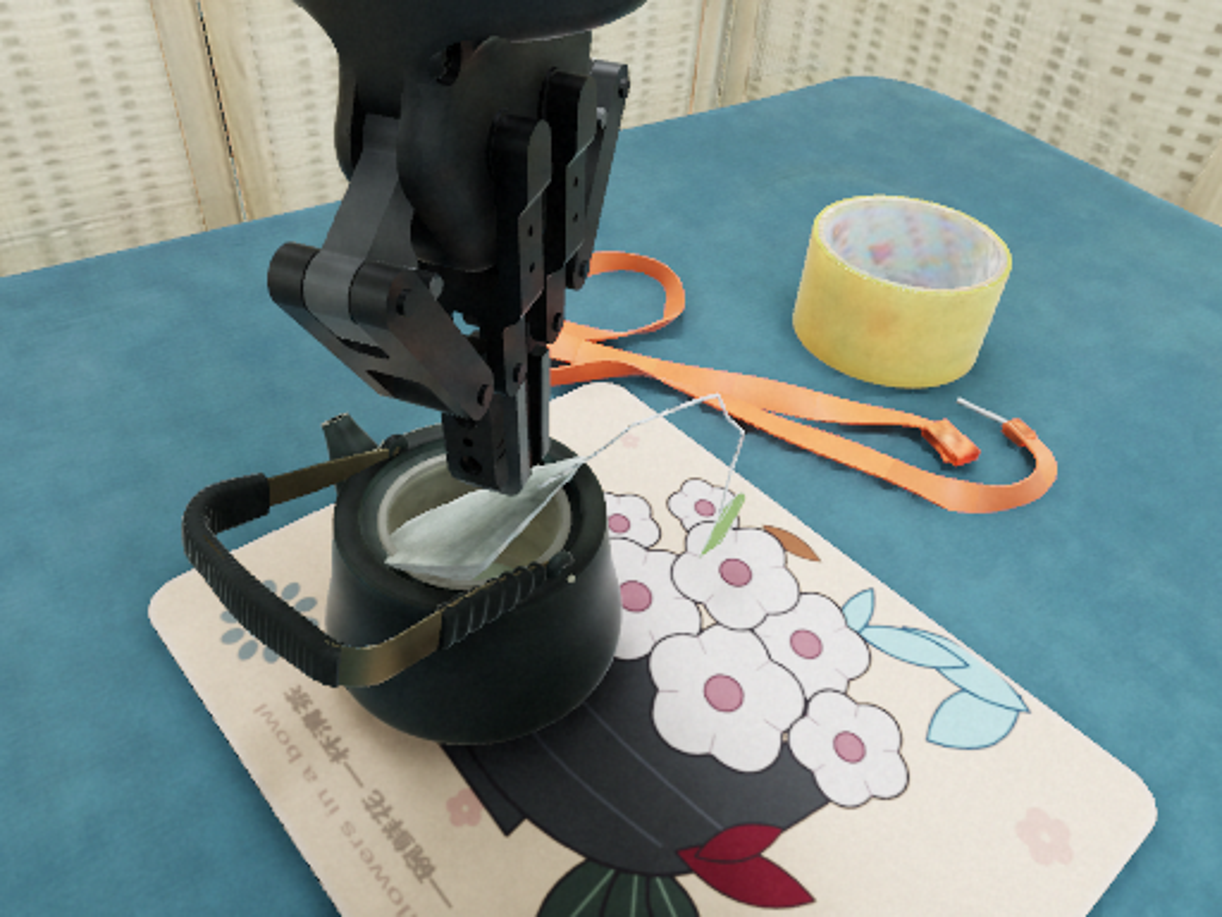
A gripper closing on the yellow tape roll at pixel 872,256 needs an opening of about 8.6 centimeters.
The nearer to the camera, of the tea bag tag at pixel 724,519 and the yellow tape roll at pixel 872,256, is the tea bag tag.
